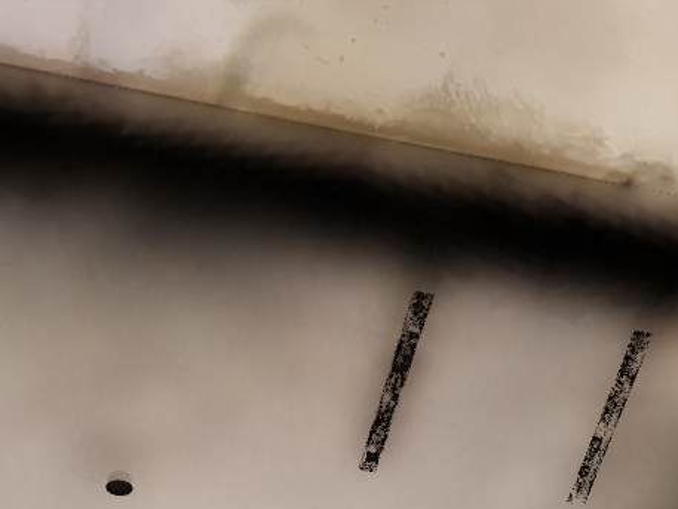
(1) Less than 600cm between the lens and the spot at pixel <377, 414>?
Solution: yes
(2) How far off is the spot at pixel <392, 374> from whoever took this picture? Give it in cm. No need to be exact.
Solution: 242
(3) I need the actual distance from the spot at pixel <419, 303> to the spot at pixel <619, 373>, not the on-screen one. Give it in cm. No need to be exact.
Solution: 32
(4) Looking at this photo, what's the depth of the spot at pixel <100, 83>? Give it in cm. No need to be exact.
Solution: 216
(5) Give the depth of the spot at pixel <619, 414> relative to the camera. Give it in cm. No need to be exact.
Solution: 248
(6) What is the distance between the camera and the spot at pixel <419, 303>? Give it in cm. No need to be exact.
Solution: 236
(7) At what distance from the camera does the spot at pixel <126, 483> appear? Give it in cm. No need to be exact.
Solution: 246
